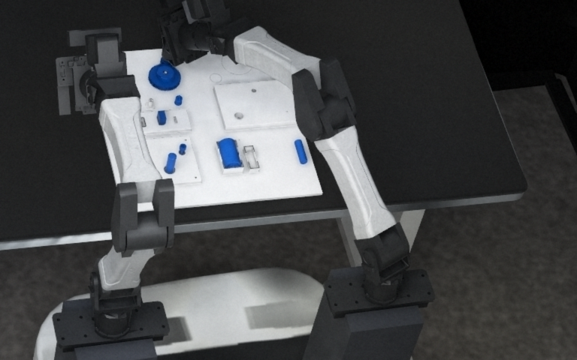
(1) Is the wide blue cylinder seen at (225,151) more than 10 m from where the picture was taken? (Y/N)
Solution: N
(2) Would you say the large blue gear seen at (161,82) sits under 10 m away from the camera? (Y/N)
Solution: Y
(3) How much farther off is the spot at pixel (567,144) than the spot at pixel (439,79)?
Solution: about 0.99 m
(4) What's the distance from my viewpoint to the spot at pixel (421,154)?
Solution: about 4.23 m
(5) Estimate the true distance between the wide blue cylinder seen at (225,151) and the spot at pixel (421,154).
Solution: about 0.39 m
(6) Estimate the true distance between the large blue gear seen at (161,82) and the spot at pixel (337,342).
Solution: about 0.62 m
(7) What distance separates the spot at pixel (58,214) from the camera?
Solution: about 3.99 m
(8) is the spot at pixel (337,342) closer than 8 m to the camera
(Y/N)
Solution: Y
